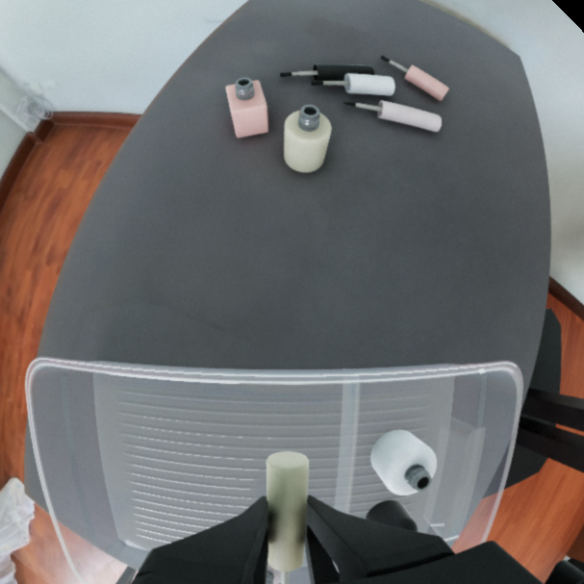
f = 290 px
how far away is the pink square bottle at (x=248, y=110) from the camera in this shot
I need it in cm. Tell me briefly.
Answer: Looks like 16.5 cm.
Give an estimate of the distance between the pink square bottle at (x=248, y=110) and the cream brush cap at (x=292, y=493). I need it in cm. Tell me briefly.
Answer: That's roughly 21.3 cm.
Depth reading at the white bottle at (x=409, y=464) in cm? Tell me briefly.
Answer: It's about 13.3 cm away.
Estimate depth: the cream bottle at (x=300, y=147). I need it in cm. Tell me briefly.
Answer: The camera is 16.2 cm from the cream bottle at (x=300, y=147).
Give the depth of the cream brush cap at (x=292, y=493) relative to the camera. I need it in cm. Tell me briefly.
Answer: About 8.4 cm.
is the point at (x=252, y=9) behind the pale pink brush cap at (x=410, y=114) depth-wise
Answer: yes
How far does the camera sit from the point at (x=348, y=353) in cm? Tell me briefly.
Answer: The point at (x=348, y=353) sits about 17.6 cm away.
At what distance from the camera does the point at (x=348, y=261) appear in cm? Tell me briefly.
Answer: It's roughly 18.4 cm from the lens.
